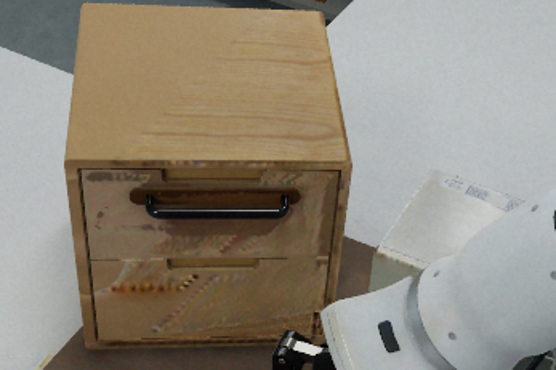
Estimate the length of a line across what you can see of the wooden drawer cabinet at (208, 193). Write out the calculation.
Actual size ≈ 46.7 cm
Endpoints: (208, 8), (208, 347)
Apparent size = 347 - 8 = 339 px
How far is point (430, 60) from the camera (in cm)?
204.3
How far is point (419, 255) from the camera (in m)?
1.36
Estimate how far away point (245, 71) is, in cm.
135.5
